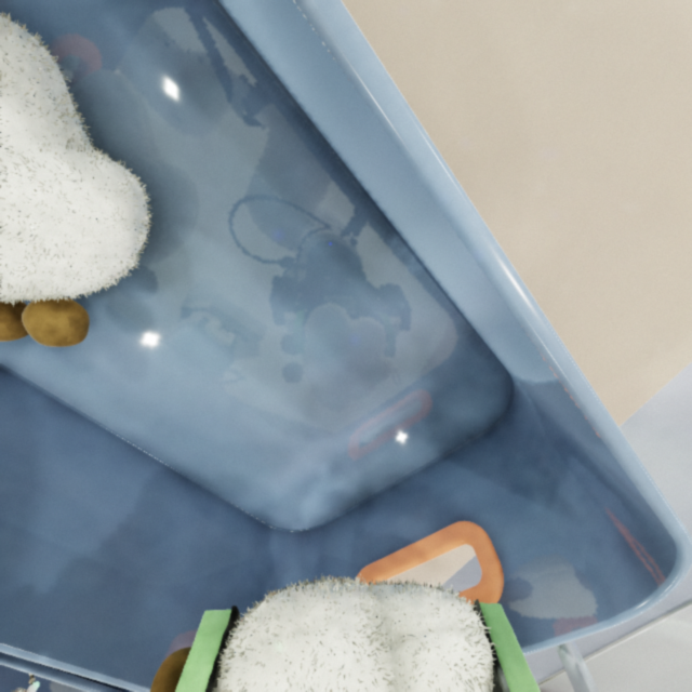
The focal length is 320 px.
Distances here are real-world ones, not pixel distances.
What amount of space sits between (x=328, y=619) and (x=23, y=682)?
0.341m

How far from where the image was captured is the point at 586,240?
0.454 feet

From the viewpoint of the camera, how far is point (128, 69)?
10.1cm

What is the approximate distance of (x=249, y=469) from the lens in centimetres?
19.0

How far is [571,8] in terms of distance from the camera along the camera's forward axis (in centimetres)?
10.3

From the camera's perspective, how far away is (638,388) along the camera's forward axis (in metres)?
0.176

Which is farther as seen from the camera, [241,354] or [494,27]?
[241,354]

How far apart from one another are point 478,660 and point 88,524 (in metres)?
0.166

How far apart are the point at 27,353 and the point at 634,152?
0.910 ft

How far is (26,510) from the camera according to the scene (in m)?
0.133

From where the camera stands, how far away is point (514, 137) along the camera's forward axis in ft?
0.395

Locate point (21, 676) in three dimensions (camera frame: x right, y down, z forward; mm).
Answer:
(-239, 243, 233)

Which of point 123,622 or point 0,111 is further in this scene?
point 123,622

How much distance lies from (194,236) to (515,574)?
0.187 m

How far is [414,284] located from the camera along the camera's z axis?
0.136 meters

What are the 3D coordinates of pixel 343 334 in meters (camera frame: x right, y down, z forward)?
(-0.001, -0.005, 0.146)

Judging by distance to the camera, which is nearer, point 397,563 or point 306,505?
point 397,563

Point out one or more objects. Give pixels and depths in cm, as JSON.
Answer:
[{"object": "white plush", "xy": [404, 639], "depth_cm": 7.7}]
